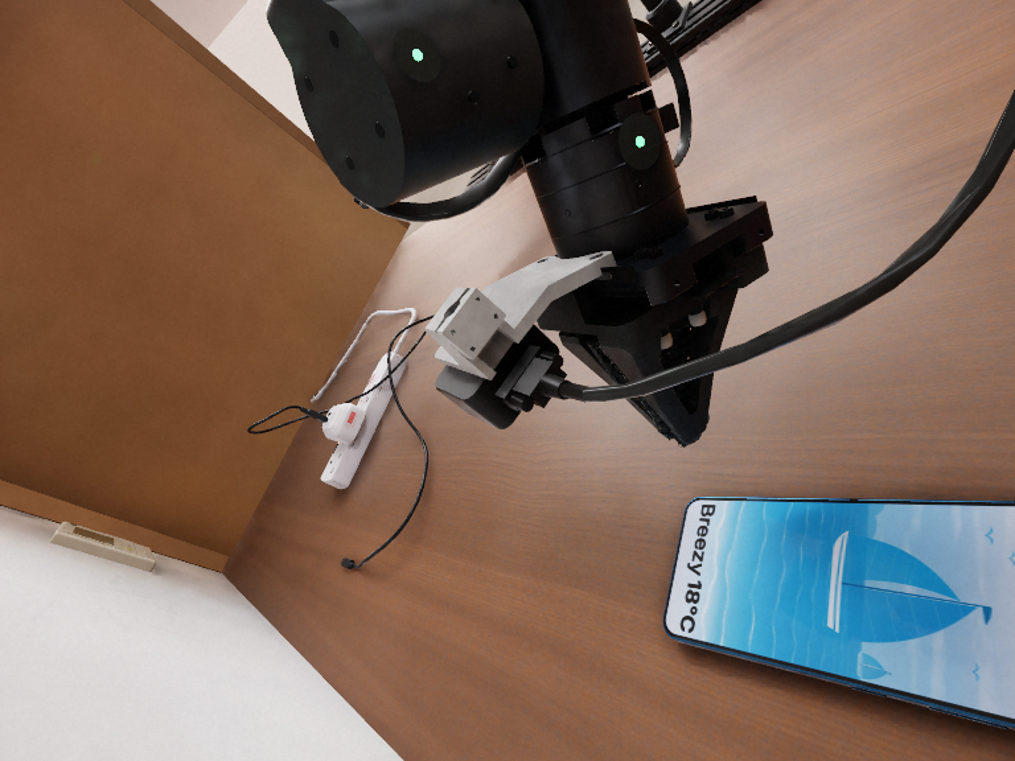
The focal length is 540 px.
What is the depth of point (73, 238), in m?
0.93
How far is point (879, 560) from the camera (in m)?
0.22
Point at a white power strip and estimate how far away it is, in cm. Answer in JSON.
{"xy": [337, 476], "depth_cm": 73.0}
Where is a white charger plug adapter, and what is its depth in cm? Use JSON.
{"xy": [344, 416], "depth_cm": 72.8}
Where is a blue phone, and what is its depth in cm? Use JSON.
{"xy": [744, 567], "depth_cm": 26.1}
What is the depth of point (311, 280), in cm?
115.7
